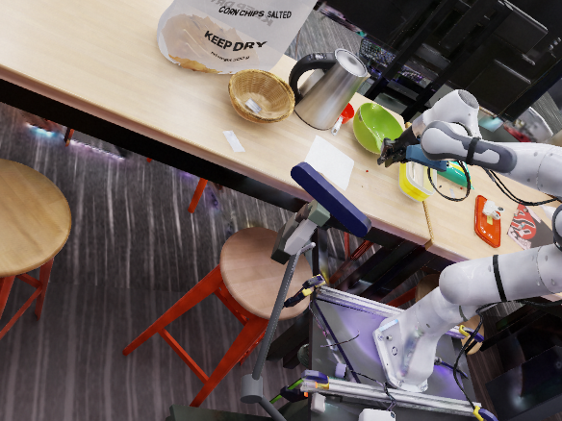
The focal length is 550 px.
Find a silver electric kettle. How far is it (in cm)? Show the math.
Location: (332, 66)
Endpoints: (297, 116), (347, 50)
Size in the image = √((347 − 297)² + (116 − 50)²) = 83 px
True size ≈ 24.6 cm
Depth = focal length × true size ÷ size in the image = 550 × 24.6 ÷ 83 = 163.0 cm
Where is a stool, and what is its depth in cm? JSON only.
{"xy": [243, 262], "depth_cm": 160.9}
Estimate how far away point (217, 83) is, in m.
1.54
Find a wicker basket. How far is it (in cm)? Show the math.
Location: (270, 99)
Endpoints: (232, 79), (290, 108)
Size in the image = √((290 − 232)² + (108 − 79)²) = 65 px
True size ≈ 17.7 cm
Depth = focal length × true size ÷ size in the image = 550 × 17.7 ÷ 65 = 149.8 cm
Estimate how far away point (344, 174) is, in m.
1.63
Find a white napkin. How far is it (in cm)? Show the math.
Location: (337, 167)
Endpoints: (310, 148), (350, 176)
Size in the image = √((350 − 310)² + (176 − 148)²) = 49 px
True size ≈ 14.5 cm
Depth = focal length × true size ÷ size in the image = 550 × 14.5 ÷ 49 = 162.8 cm
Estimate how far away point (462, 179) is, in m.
1.98
